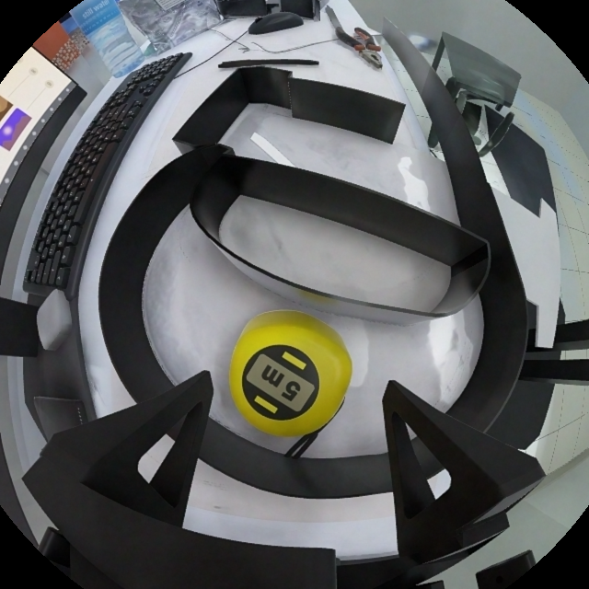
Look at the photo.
Prompt: I need to know which is nearer the camera, the black mouse near (x=280, y=21) or the pliers near (x=375, y=61).
Response: pliers

Prompt: Is the yellow tape measure near (x=294, y=385) at less than 8 cm from the camera?
Response: No.

Prompt: Note to self: check how much farther the water bottle near (x=127, y=66) is from the camera than the black keyboard near (x=65, y=269). Use cm. Round it. Number only.
Response: 9

Prompt: The surface at (x=282, y=217) is how far from the camera (cm)? Round it. Number only.
Response: 18

Prompt: Say how far the black mouse near (x=280, y=21) is from the yellow tape measure near (x=294, y=385). Use cm. Round it. Number only.
Response: 54

Prompt: Tell me the distance between the surface at (x=386, y=113) and the pliers near (x=375, y=61). Use cm. Round it. Number only.
Response: 17

